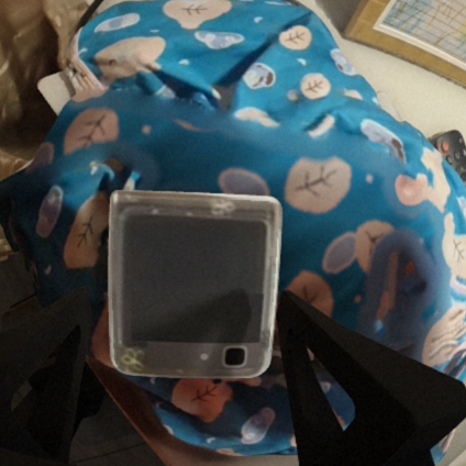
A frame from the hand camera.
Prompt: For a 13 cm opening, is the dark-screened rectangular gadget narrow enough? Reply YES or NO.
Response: YES

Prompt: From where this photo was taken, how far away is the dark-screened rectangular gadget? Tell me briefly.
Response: Close to 13.3 cm.

